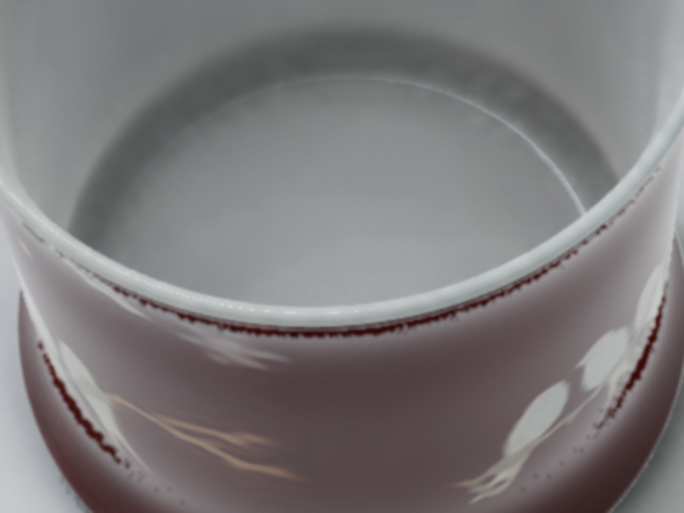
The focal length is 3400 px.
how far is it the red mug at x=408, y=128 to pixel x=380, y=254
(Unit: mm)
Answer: 20mm.
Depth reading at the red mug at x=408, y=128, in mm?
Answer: 477mm.
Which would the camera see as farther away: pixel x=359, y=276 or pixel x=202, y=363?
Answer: Pixel x=359, y=276.
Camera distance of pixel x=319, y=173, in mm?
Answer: 474mm.
